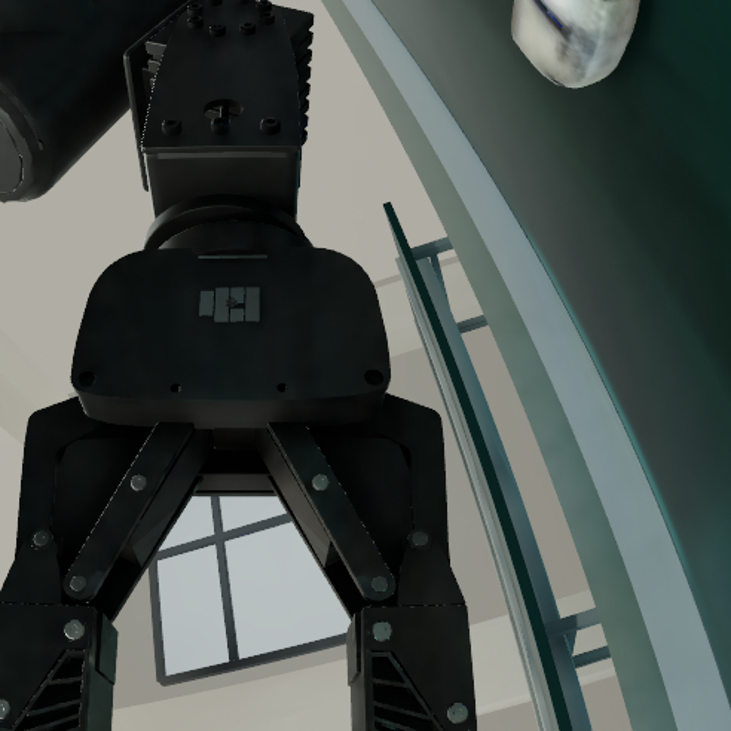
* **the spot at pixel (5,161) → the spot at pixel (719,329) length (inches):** 10.5
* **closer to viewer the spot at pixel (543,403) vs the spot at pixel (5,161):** spot at pixel (5,161)
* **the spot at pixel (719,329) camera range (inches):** 9.6
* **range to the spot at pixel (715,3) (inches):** 6.6
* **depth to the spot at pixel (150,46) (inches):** 8.6
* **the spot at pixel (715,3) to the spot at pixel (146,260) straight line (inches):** 6.7
